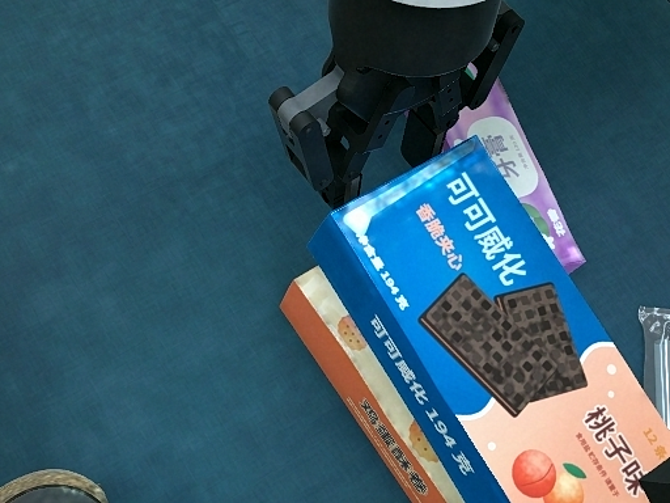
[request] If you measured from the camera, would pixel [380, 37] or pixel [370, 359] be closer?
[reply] pixel [380, 37]
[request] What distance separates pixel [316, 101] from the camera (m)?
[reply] ~0.465 meters
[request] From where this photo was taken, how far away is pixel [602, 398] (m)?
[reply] ~0.523 meters
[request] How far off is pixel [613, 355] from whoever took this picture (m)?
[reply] ~0.531 meters
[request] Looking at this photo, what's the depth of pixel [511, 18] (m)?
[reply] ~0.505 meters
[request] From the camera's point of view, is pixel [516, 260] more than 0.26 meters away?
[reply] yep
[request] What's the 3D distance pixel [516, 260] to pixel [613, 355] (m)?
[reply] ~0.069 meters
